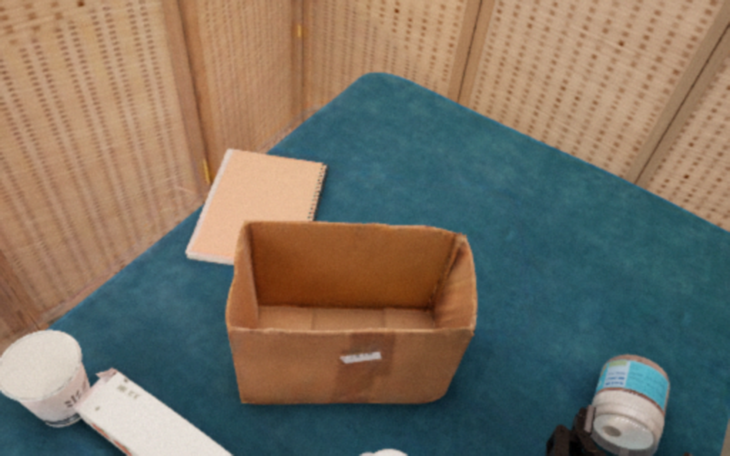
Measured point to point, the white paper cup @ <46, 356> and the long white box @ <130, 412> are 11.2 centimeters apart.
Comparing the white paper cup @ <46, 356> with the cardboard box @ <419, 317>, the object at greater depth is the cardboard box.
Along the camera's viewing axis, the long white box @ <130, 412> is 57.4 centimeters out.
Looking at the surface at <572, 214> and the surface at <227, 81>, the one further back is the surface at <227, 81>.
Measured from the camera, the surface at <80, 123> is 118.4 centimeters away.
